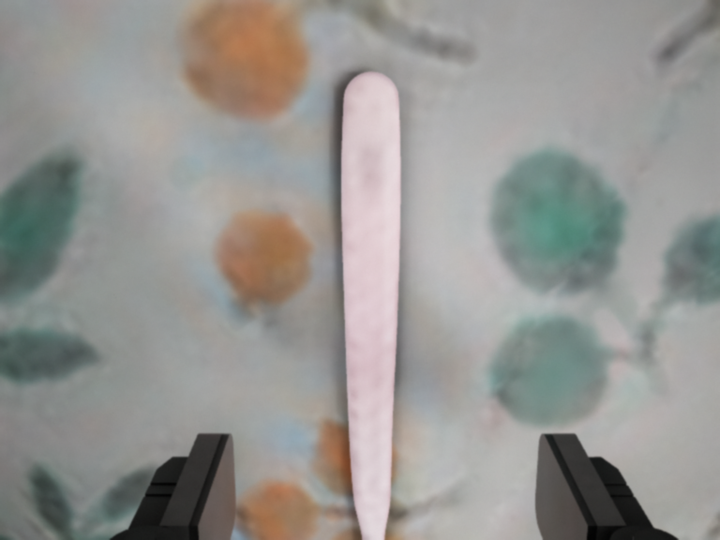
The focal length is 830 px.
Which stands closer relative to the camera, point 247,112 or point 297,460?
point 247,112

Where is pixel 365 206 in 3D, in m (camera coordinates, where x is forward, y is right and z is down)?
(0.191, 0.001, -0.015)

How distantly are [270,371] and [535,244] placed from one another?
7.4 cm

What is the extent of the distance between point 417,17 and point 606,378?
4.00 inches

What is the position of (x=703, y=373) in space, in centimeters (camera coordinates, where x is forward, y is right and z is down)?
(21.2, 8.8, 2.7)

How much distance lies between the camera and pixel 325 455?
0.715 feet

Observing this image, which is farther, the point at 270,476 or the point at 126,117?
the point at 270,476

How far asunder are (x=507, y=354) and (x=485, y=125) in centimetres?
5.8

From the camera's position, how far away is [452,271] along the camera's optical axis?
0.670 ft

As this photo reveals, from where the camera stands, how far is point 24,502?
0.222 metres

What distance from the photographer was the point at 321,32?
0.188 m

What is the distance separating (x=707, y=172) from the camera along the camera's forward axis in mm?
198

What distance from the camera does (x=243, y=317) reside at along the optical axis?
0.207 m

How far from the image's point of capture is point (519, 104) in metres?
0.193

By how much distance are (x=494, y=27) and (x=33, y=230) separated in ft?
0.393

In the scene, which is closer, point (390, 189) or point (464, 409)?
point (390, 189)

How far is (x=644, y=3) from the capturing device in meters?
0.187

